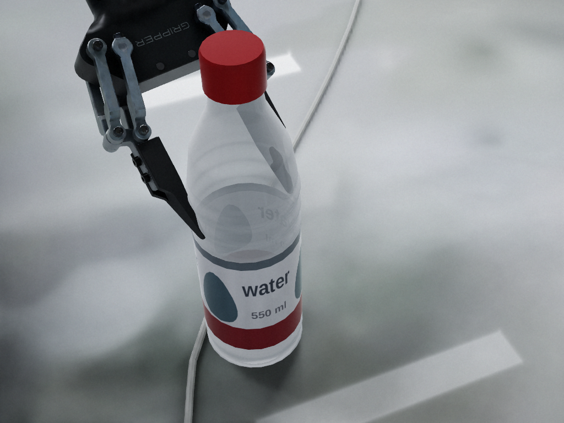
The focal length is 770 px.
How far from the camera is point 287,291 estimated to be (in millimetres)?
449

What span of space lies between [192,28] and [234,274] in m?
0.138

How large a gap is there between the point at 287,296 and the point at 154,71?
5.88 inches

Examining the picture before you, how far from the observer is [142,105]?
0.403 metres

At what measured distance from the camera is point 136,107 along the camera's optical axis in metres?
0.402

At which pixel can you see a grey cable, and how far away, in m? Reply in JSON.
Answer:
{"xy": [351, 20], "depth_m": 0.791}

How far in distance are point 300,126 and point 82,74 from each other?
277 mm

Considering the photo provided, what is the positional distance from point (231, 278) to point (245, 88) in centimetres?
11.8

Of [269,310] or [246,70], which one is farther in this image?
[269,310]

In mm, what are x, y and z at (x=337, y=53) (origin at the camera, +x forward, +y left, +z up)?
(748, -54, 153)

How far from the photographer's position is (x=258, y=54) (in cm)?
35.7

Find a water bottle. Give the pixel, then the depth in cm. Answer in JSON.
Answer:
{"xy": [245, 314], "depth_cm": 44.9}

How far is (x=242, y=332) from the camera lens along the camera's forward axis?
0.462m

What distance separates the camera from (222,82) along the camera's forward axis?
0.357 meters

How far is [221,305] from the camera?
45.1 centimetres

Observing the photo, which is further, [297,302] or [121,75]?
[297,302]

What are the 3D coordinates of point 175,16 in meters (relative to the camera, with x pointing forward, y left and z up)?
(0.427, 0.059, 0.108)

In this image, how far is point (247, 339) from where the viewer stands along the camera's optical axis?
0.465m

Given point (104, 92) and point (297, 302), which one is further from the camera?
point (297, 302)
